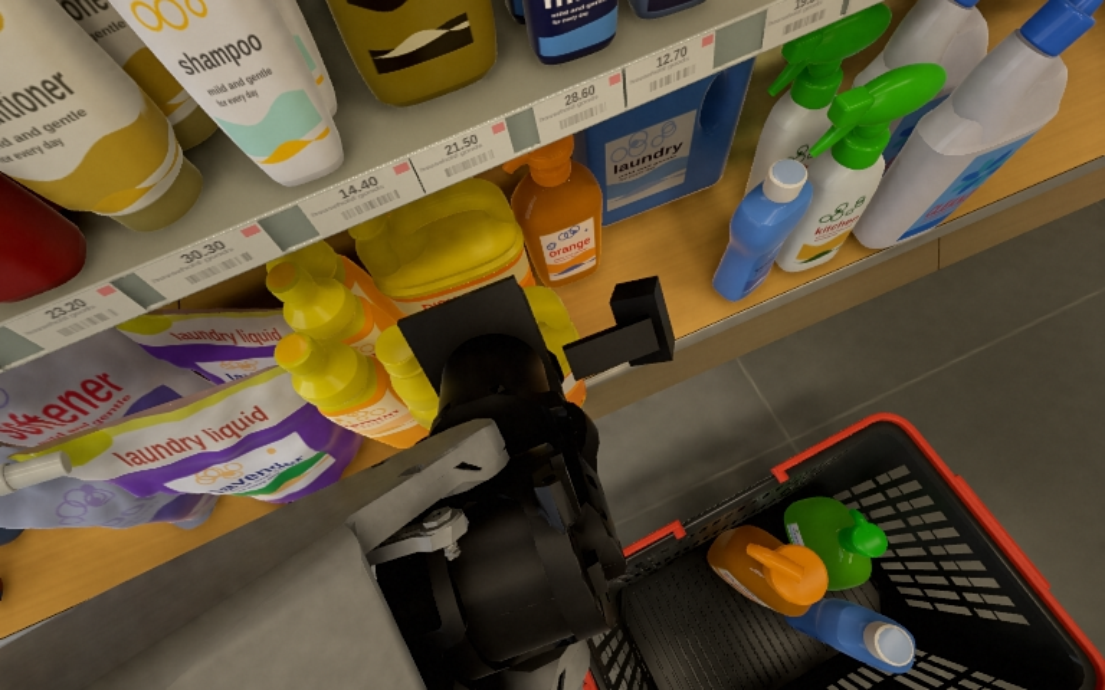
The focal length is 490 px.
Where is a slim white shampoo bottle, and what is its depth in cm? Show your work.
Position in the image: (272, 112)
Endpoints: (199, 104), (287, 27)
Span in the image = √((287 − 199)² + (104 − 27)²) = 117 px
Real span ≈ 4.9 cm
Distance = focal length × real span / span in the image = 490 × 4.9 / 117 = 20.5 cm
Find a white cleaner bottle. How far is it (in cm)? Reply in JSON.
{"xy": [986, 131], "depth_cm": 39.1}
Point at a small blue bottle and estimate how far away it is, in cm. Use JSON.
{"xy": [774, 222], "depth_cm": 41.6}
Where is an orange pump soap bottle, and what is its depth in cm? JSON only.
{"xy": [541, 212], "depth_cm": 45.3}
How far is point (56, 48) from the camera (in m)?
0.18
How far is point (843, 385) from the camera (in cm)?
66.7
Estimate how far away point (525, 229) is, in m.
0.47
